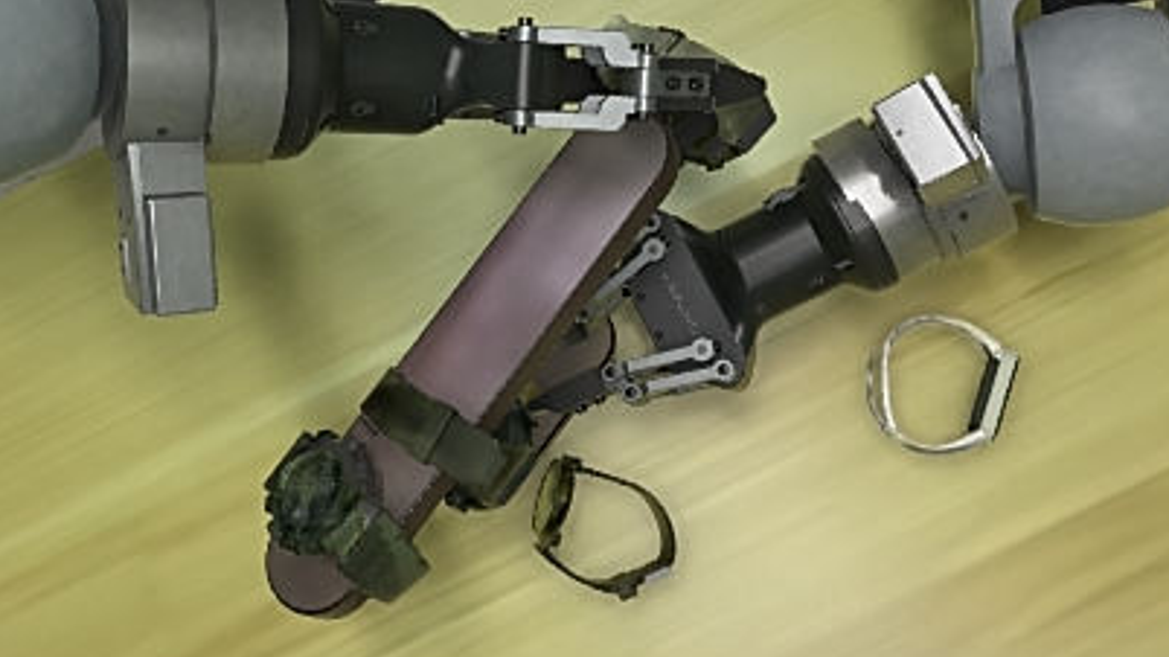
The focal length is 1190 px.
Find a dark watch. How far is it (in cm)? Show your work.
Location: (556, 516)
Opposite edges: (535, 500), (674, 563)
Apparent size = √((674 - 535)² + (563 - 500)²) = 153 px
Real size ≈ 7.6 cm
Distance = focal length × real size / apparent size = 1190 × 7.6 / 153 = 59.1 cm
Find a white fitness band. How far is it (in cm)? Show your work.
Location: (1007, 361)
Opposite edges: (917, 452), (955, 317)
Apparent size = √((955 - 917)² + (452 - 317)²) = 140 px
Real size ≈ 6.9 cm
Distance = focal length × real size / apparent size = 1190 × 6.9 / 140 = 58.6 cm
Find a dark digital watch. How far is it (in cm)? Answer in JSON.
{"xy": [492, 484], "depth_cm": 47.3}
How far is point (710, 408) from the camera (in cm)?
60.6
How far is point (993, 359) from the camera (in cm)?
57.2
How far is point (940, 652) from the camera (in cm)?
55.6
